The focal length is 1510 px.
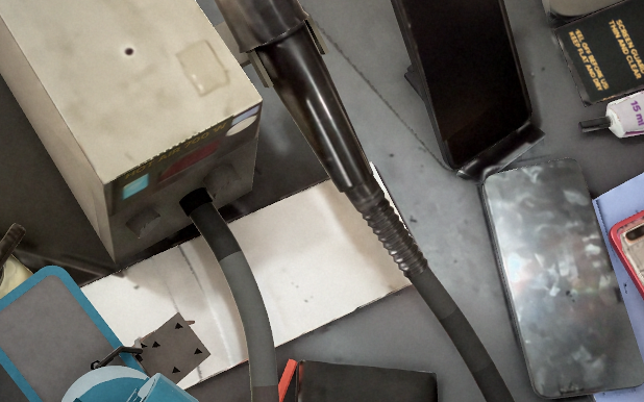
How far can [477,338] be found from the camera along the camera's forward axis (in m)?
0.94

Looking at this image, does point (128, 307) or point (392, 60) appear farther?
point (392, 60)

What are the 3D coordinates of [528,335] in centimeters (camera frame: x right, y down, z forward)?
(13.6, 8.9, 99.1)

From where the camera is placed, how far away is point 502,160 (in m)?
1.03

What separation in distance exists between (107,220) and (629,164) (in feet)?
1.23

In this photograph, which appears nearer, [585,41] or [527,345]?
[527,345]

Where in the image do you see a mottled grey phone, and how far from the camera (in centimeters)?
[538, 208], 102.0 centimeters

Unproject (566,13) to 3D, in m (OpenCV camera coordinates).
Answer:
(0.173, -0.133, 1.068)

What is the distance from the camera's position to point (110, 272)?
996 mm

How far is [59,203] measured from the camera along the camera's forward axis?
1.01m

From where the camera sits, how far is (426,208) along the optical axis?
1029 mm

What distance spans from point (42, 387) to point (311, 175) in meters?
0.40

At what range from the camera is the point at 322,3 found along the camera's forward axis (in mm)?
1071

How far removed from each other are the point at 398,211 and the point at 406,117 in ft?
0.23

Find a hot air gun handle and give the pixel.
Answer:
[250,16]

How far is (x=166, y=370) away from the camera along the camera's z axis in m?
0.75

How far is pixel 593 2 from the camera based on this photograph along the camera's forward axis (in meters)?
1.07

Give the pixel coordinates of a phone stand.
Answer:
(522, 141)

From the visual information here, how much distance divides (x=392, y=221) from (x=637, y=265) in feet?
0.65
